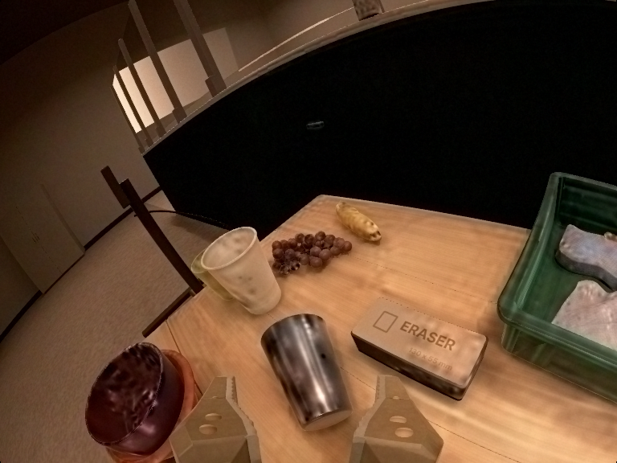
The range from the camera to the yellow banana at (x=346, y=216) is 45 centimetres.
The range from the camera to the kitchen sponge at (x=585, y=246) is 20 centimetres.
The range from the camera to the white cup at (x=251, y=272) is 33 centimetres.
The range from the camera to the dark red grapes at (x=315, y=243) is 45 centimetres.
The range from the camera to the rectangular block at (x=402, y=338) is 22 centimetres.
The range from the camera to the spot at pixel (x=353, y=362) is 26 centimetres.
In this photo, of the spot at pixel (x=479, y=272) and the spot at pixel (x=234, y=231), the more distant one is the spot at pixel (x=234, y=231).
